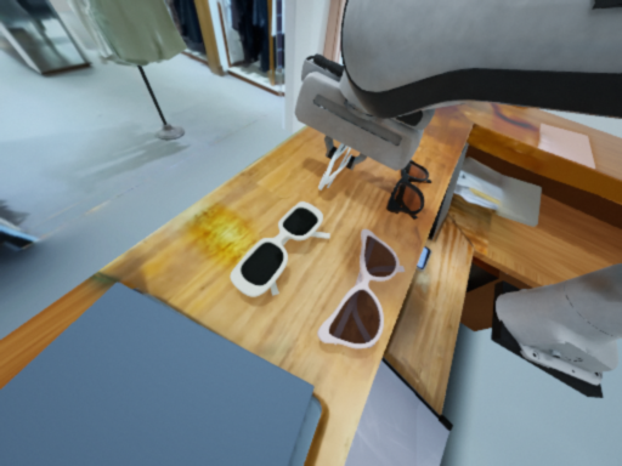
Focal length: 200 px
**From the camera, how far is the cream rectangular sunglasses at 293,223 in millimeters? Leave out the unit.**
284

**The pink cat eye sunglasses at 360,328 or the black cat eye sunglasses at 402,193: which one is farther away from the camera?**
black cat eye sunglasses

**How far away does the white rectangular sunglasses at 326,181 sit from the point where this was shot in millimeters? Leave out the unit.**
333

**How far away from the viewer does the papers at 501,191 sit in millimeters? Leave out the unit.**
782

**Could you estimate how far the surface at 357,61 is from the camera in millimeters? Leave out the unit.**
134

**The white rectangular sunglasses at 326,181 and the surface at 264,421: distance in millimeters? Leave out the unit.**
298

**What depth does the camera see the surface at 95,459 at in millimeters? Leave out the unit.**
147

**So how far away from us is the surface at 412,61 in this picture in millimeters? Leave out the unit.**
113

